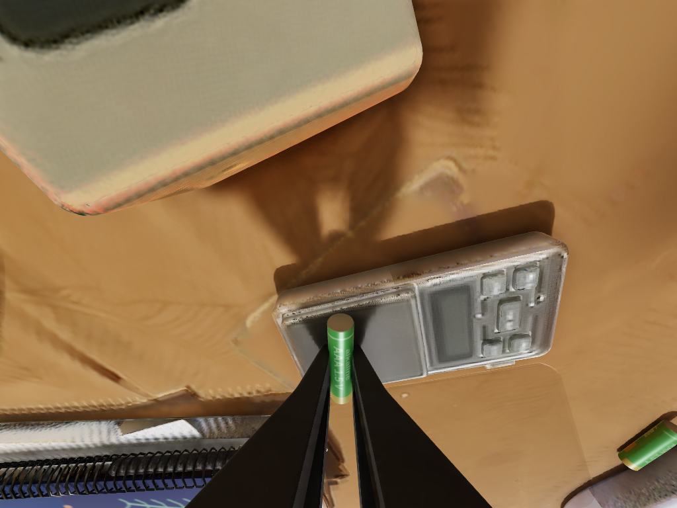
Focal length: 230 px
the silver pocket scale at (451, 308) observed depth: 99 mm
the spot at pixel (398, 284) distance from lens: 93 mm
which nearer the spot at pixel (213, 404) or the green battery at (342, 345): the green battery at (342, 345)
which farther the spot at pixel (627, 396) or the spot at pixel (190, 280): the spot at pixel (627, 396)
the spot at pixel (215, 278) depth (from camera): 109 mm
the spot at pixel (553, 276) distance from viewpoint: 92 mm
the spot at pixel (377, 282) z distance from camera: 95 mm
